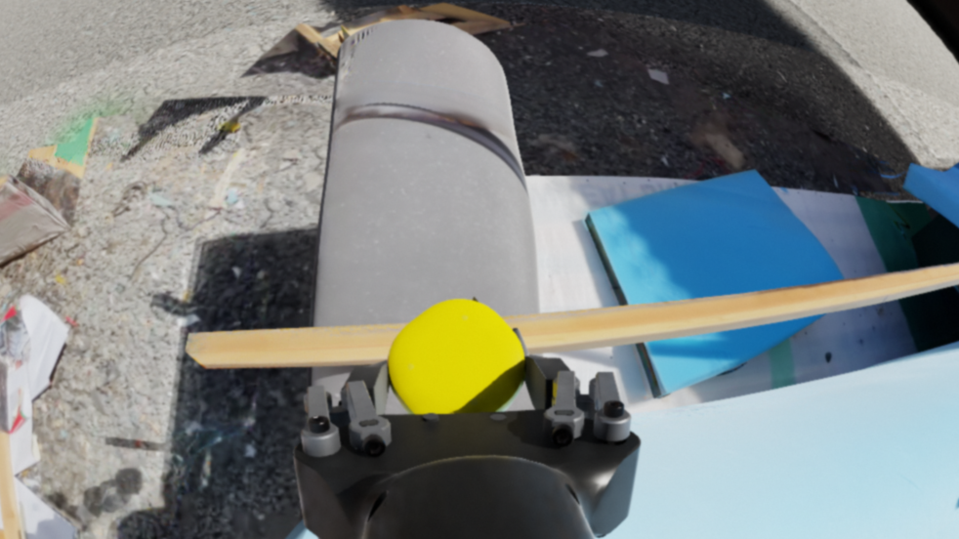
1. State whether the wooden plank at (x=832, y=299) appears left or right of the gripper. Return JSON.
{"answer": "right"}
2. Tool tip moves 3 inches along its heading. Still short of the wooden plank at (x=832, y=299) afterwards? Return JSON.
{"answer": true}
